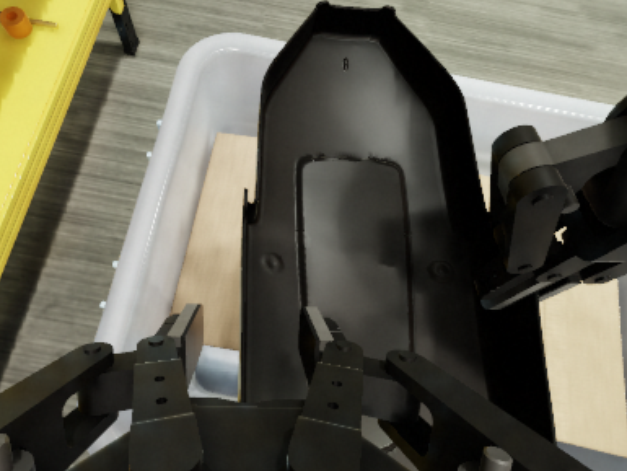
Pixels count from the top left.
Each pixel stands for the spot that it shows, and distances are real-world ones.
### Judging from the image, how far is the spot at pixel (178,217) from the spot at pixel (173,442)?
The distance is about 33.4 cm.

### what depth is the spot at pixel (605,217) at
I'd say 13.4 cm.

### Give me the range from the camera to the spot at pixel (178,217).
The camera is 35.8 cm from the spot at pixel (178,217).

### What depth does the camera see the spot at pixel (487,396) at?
19.8 cm from the camera.

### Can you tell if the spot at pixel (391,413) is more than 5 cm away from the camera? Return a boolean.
true

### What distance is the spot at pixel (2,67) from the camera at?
About 62.8 cm.

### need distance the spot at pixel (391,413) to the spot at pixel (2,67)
They're about 92.2 cm apart.

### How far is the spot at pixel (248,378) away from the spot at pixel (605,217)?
My estimate is 15.6 cm.

